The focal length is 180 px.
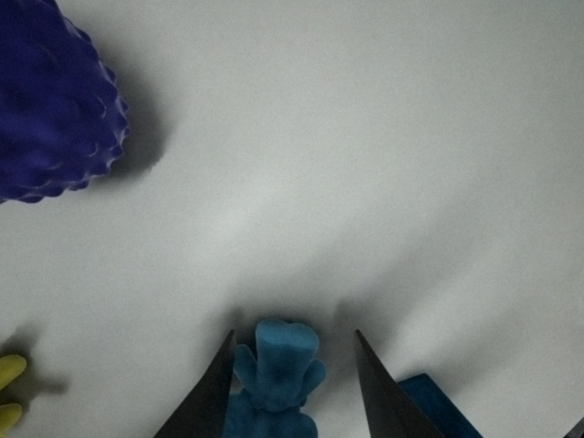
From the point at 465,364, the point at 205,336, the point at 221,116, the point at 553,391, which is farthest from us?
the point at 553,391

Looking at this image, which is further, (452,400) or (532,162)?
(452,400)

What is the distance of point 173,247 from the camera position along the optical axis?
118mm

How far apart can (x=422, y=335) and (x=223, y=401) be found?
0.564 ft

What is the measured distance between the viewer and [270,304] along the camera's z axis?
136 millimetres

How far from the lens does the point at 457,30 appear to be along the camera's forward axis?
12.4 cm

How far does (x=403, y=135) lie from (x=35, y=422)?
1.103 ft

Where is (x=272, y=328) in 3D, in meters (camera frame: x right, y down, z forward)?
(-0.014, 0.077, 0.124)

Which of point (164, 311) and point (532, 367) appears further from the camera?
point (532, 367)

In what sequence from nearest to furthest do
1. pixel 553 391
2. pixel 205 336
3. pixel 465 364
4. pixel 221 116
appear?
pixel 221 116 < pixel 205 336 < pixel 465 364 < pixel 553 391

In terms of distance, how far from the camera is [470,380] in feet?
0.602

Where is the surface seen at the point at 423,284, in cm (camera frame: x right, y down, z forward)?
(11.3, 5.7, 15.5)

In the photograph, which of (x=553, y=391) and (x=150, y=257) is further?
(x=553, y=391)

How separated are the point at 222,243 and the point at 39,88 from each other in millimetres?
95

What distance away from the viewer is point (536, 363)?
195 mm

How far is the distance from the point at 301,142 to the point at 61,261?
0.172m

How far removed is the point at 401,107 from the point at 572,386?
0.379 metres

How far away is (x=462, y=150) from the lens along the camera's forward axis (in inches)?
5.49

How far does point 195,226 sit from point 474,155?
0.712 feet

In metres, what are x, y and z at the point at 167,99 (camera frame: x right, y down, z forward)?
(-0.075, -0.071, 0.104)

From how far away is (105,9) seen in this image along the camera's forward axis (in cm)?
9.3

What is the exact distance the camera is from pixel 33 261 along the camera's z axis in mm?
106

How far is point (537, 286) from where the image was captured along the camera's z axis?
0.176 meters
